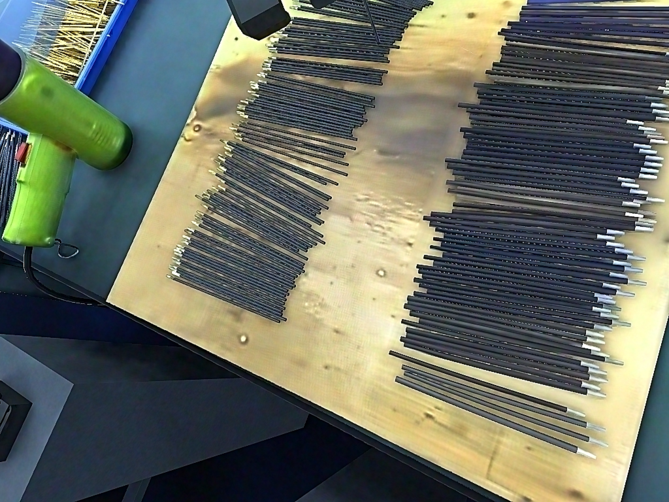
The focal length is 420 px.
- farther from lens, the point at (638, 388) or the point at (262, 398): point at (262, 398)
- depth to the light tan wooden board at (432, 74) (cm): 37.4
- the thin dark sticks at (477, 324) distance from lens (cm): 30.8
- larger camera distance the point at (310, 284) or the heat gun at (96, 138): heat gun at (96, 138)
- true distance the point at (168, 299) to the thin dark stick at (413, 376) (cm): 24.2
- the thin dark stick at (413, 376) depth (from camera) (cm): 31.4
